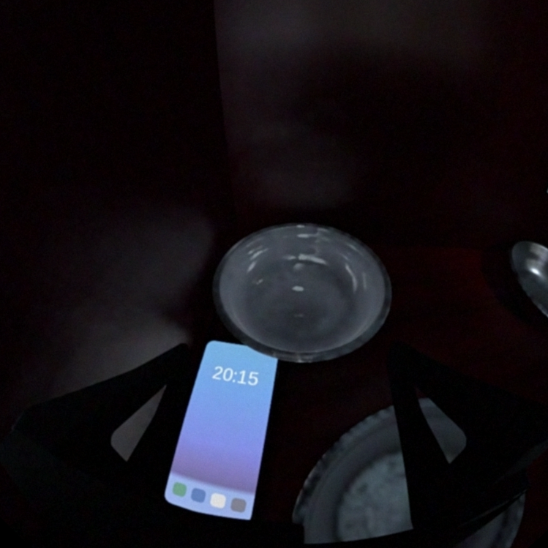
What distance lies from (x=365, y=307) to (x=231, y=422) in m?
0.17

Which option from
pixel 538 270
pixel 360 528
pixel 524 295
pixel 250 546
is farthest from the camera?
pixel 538 270

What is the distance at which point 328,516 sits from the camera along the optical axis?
140mm

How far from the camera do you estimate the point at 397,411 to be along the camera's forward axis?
0.294 feet

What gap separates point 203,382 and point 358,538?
19.5 centimetres

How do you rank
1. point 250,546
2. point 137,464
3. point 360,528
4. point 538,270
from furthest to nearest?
point 538,270 → point 360,528 → point 137,464 → point 250,546

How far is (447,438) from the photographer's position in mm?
162

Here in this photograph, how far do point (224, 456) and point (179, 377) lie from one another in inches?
5.17

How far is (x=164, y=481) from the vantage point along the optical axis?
0.248 ft

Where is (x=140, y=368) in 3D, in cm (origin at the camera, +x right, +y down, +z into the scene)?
(-4.6, 3.3, 7.9)

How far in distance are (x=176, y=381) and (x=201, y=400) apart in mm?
133

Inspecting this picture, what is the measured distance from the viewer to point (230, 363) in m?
0.24

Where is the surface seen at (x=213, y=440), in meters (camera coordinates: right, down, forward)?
(-0.051, 0.140, 0.187)

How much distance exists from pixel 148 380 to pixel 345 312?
0.24 meters

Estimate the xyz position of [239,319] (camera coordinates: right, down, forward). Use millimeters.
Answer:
(-34, 45, 258)

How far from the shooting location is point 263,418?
201 mm

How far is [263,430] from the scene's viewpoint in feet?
0.64

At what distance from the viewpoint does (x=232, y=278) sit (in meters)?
0.28

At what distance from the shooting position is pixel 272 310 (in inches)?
11.28

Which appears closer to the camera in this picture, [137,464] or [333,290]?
[137,464]

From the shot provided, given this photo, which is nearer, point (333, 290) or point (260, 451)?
point (260, 451)

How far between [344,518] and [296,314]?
207mm

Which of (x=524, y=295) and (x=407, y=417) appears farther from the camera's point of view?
(x=524, y=295)
